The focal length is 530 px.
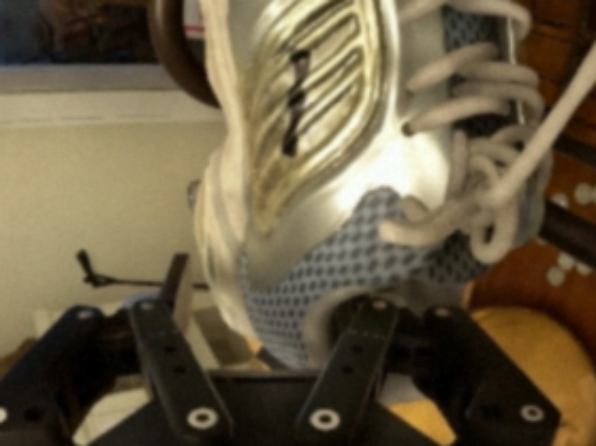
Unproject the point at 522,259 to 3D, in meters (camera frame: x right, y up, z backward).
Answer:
(0.239, -0.040, -0.525)

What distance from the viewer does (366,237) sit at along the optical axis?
14.0cm

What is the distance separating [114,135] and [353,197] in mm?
1711

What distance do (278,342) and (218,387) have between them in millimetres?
62

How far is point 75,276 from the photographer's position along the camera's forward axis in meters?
1.981

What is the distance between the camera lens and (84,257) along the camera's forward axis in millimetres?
1870

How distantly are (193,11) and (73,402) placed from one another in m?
1.680

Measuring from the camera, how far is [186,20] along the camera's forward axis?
1.603 meters

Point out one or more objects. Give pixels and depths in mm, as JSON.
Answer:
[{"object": "sneaker", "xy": [353, 65], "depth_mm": 135}]

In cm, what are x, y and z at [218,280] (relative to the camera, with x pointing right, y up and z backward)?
(-3.2, -2.3, -20.9)

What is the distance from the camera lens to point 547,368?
471 mm

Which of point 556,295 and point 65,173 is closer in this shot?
point 556,295

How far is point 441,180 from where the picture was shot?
0.129m

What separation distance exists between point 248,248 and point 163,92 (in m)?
1.606

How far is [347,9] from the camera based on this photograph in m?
0.130

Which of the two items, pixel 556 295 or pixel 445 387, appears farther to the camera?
pixel 556 295

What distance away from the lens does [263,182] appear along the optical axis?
161mm

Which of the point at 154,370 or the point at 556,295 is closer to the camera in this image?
the point at 154,370
